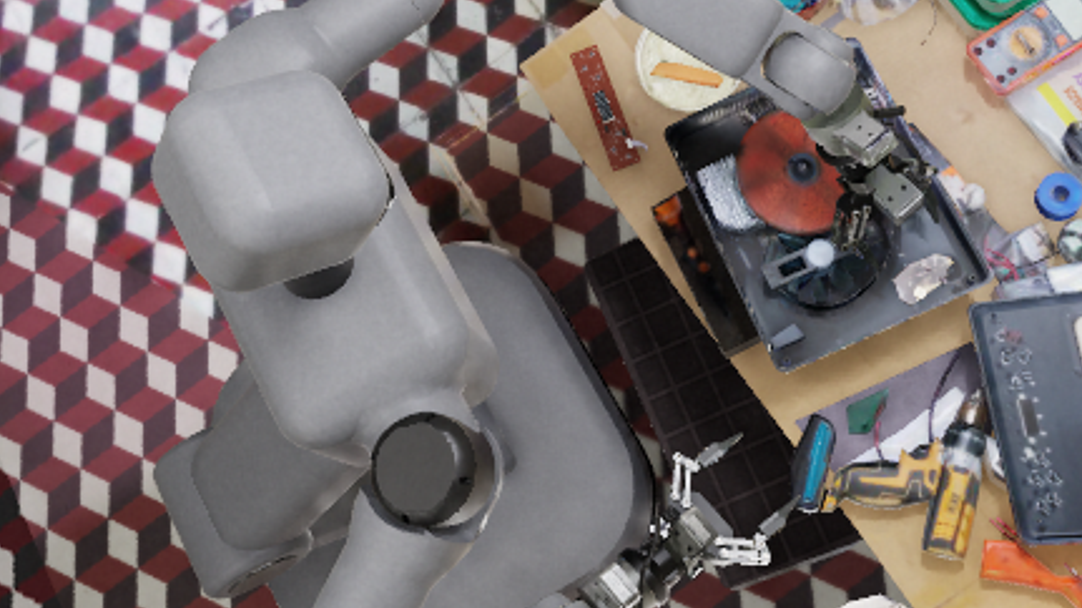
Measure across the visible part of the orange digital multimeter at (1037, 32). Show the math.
Real size ≈ 8.1 cm
Edges: (1023, 10), (1058, 65)
Size in pixels = √((1058 − 1023)² + (65 − 10)²) = 65 px
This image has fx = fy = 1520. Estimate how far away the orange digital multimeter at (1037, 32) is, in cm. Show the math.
Distance = focal length × real size ÷ size in pixels = 1520 × 8.1 ÷ 65 = 189.4 cm
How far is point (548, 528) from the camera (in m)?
2.24
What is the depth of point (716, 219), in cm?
191.2
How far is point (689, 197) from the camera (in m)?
1.94
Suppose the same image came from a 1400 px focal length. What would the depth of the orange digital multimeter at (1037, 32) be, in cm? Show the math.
Distance = focal length × real size ÷ size in pixels = 1400 × 8.1 ÷ 65 = 174.5 cm
